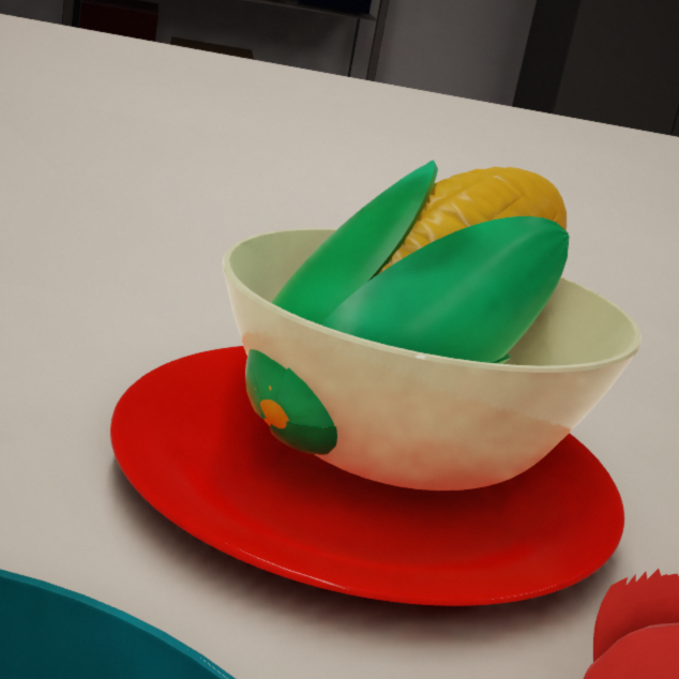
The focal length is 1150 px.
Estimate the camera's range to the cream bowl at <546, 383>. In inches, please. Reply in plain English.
The z-distance from the camera to the cream bowl at <546, 383> is 7.5 inches.
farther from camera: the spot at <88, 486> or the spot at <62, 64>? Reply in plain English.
Of the spot at <88, 486> and the spot at <62, 64>, the more distant from the viewpoint is the spot at <62, 64>.
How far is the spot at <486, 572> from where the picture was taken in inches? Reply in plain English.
The z-distance from the camera to the spot at <486, 572> is 7.6 inches.
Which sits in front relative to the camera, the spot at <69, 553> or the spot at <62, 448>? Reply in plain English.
Between the spot at <62, 448> and the spot at <69, 553>, the nearer to the camera turns out to be the spot at <69, 553>.
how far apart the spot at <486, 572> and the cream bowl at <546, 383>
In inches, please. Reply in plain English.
Going straight from the spot at <486, 572> to the cream bowl at <546, 383> covers 1.3 inches.
